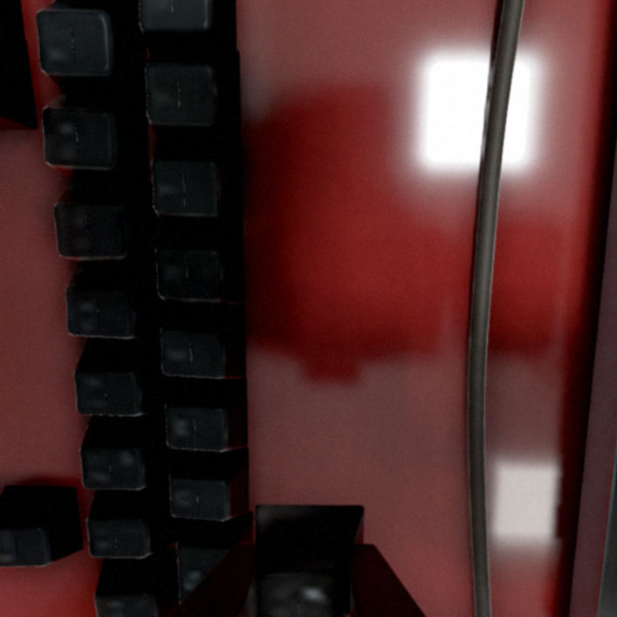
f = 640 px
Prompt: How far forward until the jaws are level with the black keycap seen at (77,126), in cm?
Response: 4.0 centimeters

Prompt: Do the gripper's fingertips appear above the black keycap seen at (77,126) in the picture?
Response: no

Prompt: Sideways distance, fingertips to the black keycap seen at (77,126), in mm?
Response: left 45 millimeters

